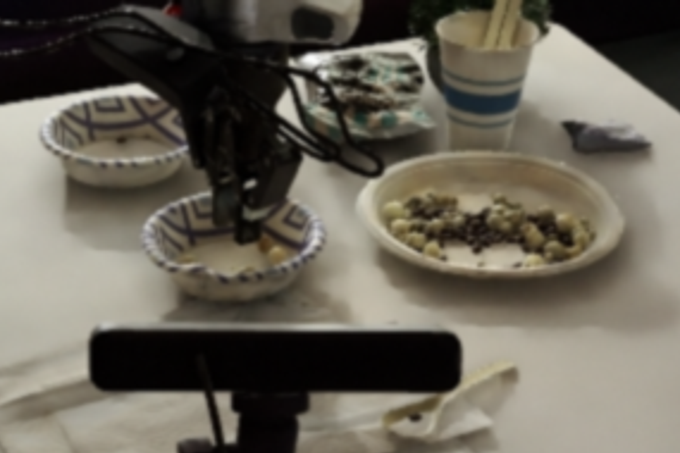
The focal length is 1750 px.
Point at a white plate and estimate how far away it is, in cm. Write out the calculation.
Location: (533, 172)
Edge pixels: (357, 215), (624, 215)
Apparent size = 624 - 357 = 267 px
Real size ≈ 22.4 cm
Distance = focal length · real size / apparent size = 1750 · 22.4 / 267 = 146.8 cm
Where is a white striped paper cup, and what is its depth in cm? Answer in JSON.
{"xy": [473, 108], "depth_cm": 157.1}
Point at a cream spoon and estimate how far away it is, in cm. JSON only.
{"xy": [478, 375], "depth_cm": 129.1}
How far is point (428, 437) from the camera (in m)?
1.232
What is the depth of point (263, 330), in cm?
79.8
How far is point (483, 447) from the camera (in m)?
1.233
